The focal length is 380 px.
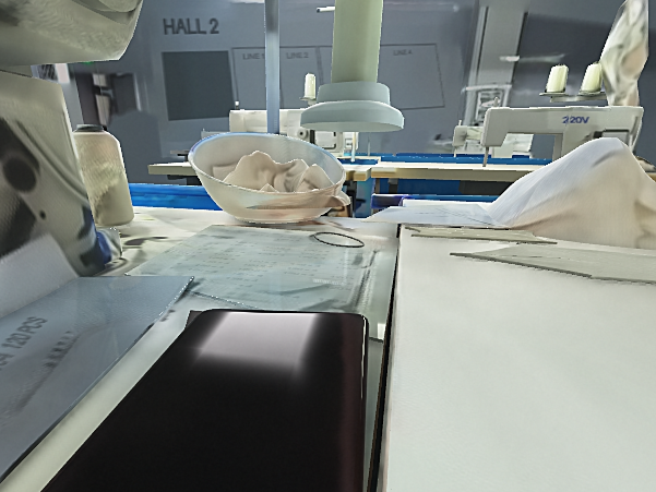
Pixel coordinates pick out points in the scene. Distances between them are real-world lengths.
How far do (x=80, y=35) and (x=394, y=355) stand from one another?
0.643 ft

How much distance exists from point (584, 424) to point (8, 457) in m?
0.161

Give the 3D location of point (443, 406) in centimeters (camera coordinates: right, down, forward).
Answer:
(3.2, 4.7, 10.6)

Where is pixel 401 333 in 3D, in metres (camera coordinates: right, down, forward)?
(0.028, 0.036, 0.151)

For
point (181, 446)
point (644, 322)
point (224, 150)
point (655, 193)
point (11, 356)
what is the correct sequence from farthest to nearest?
point (224, 150) → point (655, 193) → point (644, 322) → point (11, 356) → point (181, 446)

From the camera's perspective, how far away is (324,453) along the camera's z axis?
0.093 meters

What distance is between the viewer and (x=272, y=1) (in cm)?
55.3

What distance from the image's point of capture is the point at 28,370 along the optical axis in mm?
137

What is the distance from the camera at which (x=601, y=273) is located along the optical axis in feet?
0.761

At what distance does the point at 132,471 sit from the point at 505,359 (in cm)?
12.2

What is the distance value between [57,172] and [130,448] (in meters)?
0.203

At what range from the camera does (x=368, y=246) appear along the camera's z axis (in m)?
0.355

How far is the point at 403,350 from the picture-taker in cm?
13.7

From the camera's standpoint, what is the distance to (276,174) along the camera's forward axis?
0.496 metres

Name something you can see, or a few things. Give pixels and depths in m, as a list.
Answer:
- white bowl [207, 166]: 0.483 m

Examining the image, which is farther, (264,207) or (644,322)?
(264,207)

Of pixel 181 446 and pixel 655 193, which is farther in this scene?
pixel 655 193

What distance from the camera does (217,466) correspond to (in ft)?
0.284
